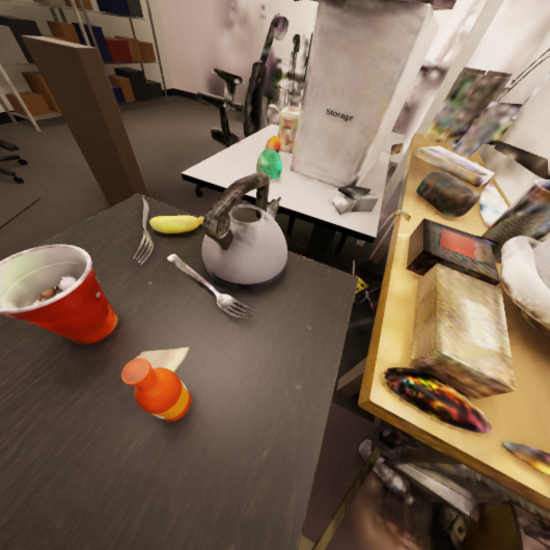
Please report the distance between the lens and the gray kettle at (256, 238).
I'd say 28.6 cm.
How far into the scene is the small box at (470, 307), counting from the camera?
Estimated at 26.5 cm.
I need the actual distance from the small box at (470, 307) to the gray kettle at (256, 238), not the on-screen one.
Estimated: 28.4 cm.
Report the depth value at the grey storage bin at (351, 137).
I'd say 67.8 cm.
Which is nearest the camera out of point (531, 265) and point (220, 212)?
point (220, 212)
